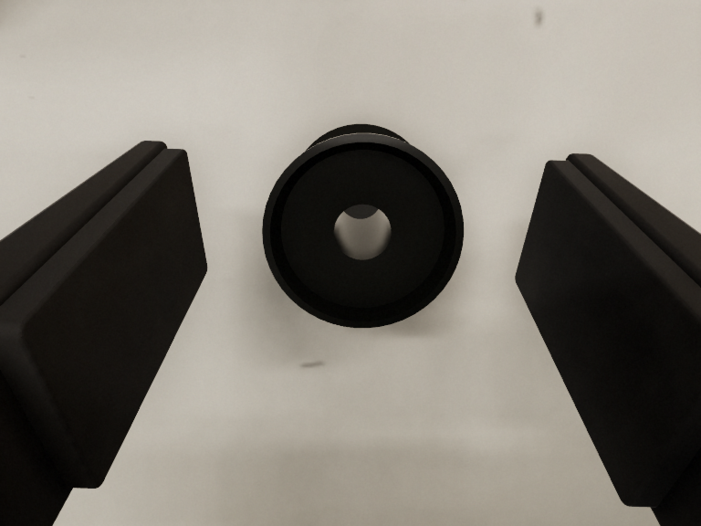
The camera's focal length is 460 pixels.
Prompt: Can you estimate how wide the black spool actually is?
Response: 3.1 centimeters

